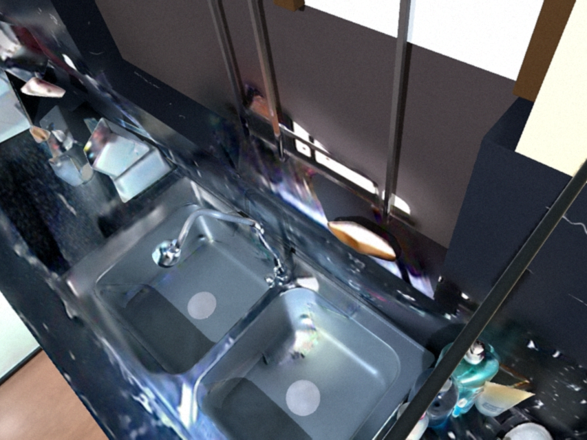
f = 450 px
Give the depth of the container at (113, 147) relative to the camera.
Around 1.234 m

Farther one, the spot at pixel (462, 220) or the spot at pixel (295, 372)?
The spot at pixel (295, 372)

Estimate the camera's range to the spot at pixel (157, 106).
Around 1.235 m

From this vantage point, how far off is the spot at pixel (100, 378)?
Around 1.007 m

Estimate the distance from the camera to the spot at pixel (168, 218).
Around 1.261 m

